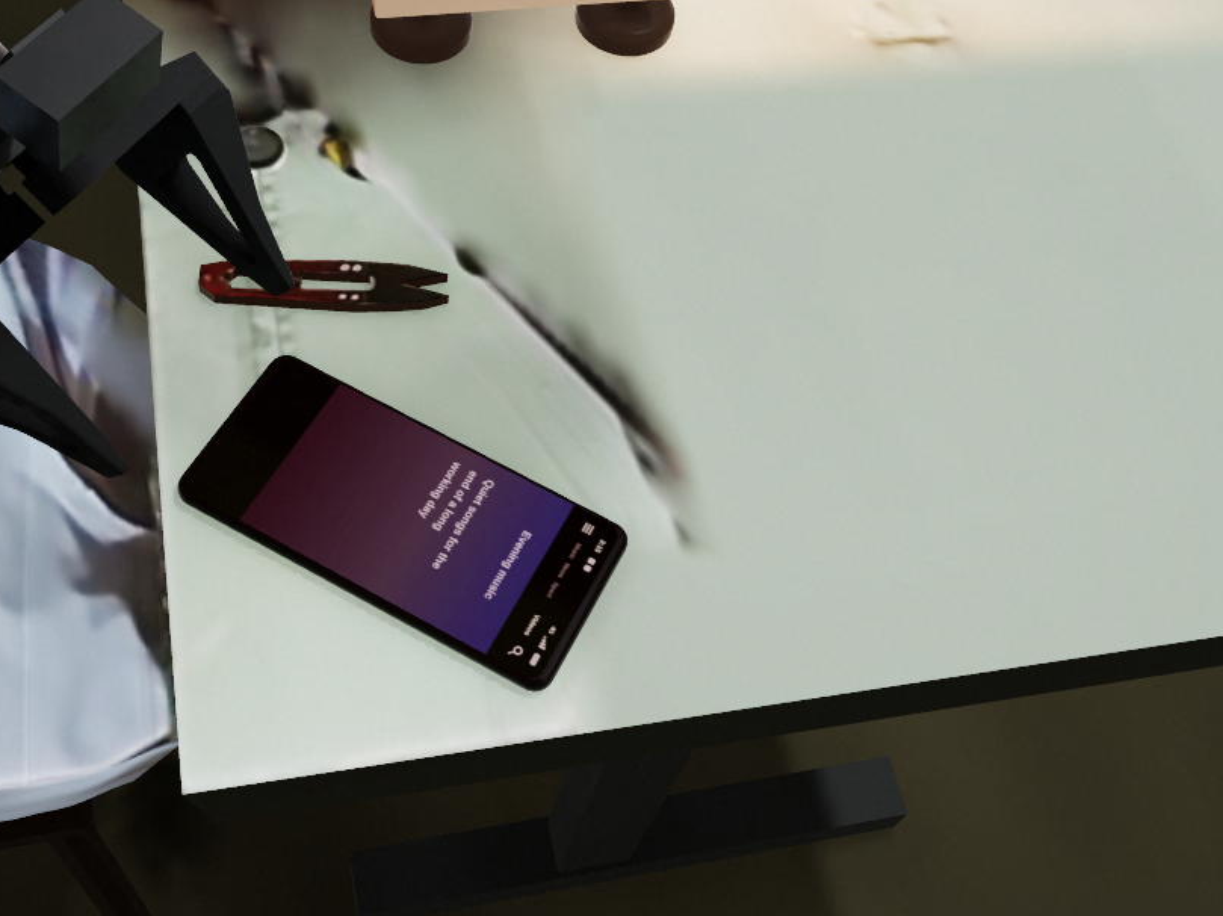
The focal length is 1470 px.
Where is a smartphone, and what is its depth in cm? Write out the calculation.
Pixel: (490, 566)
Endpoints: (227, 418), (588, 616)
Span in the image = √((588 − 227)² + (616 − 418)²) = 412 px
True span ≈ 16.0 cm
Depth = focal length × true span ÷ span in the image = 1470 × 16.0 ÷ 412 = 57.1 cm
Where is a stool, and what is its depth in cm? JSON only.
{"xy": [68, 835], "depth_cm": 81.9}
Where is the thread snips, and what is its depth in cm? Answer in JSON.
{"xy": [398, 286], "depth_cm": 61.8}
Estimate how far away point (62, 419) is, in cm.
46.0
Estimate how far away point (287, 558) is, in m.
0.548
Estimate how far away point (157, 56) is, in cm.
41.7
